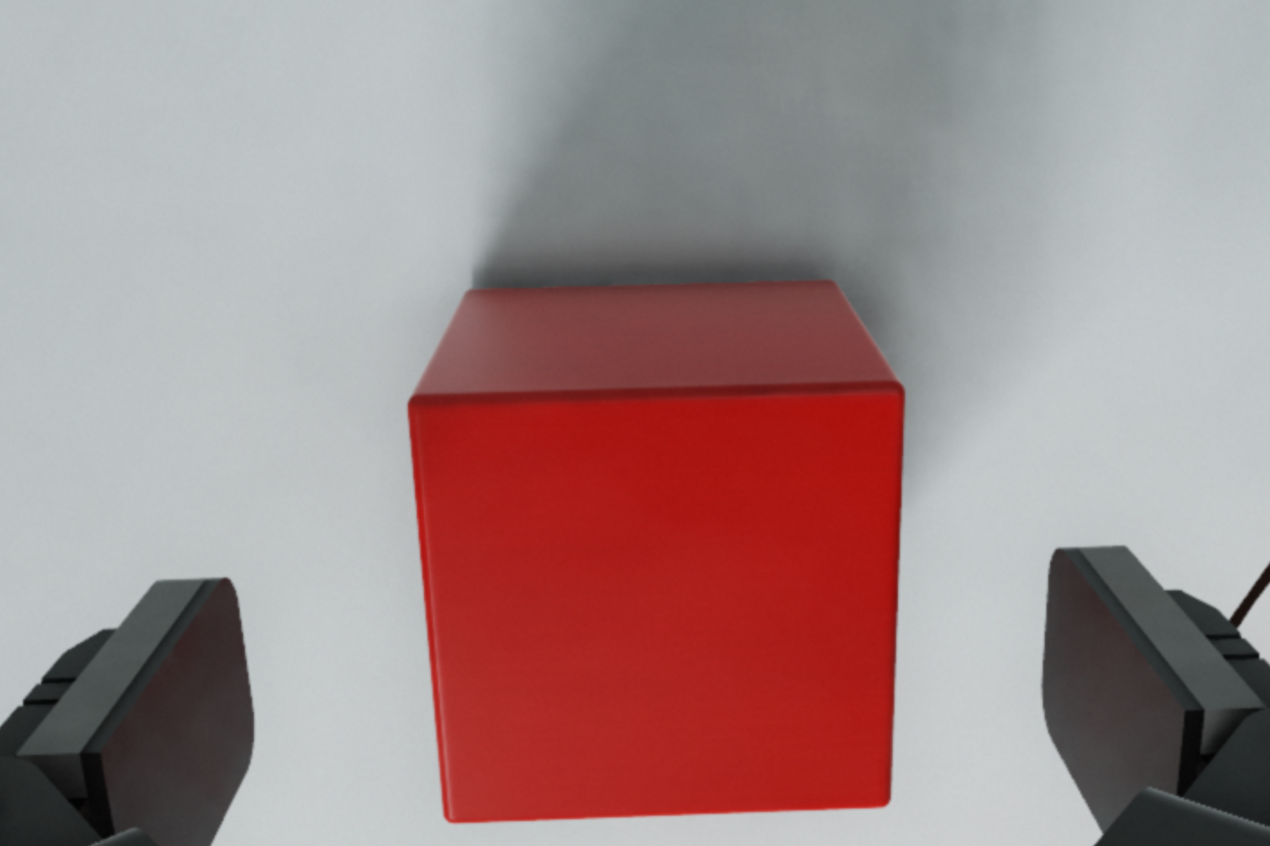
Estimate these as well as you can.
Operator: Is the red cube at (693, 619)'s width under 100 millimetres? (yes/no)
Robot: Yes
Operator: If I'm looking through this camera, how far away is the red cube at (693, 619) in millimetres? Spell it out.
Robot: One hundred forty-five millimetres
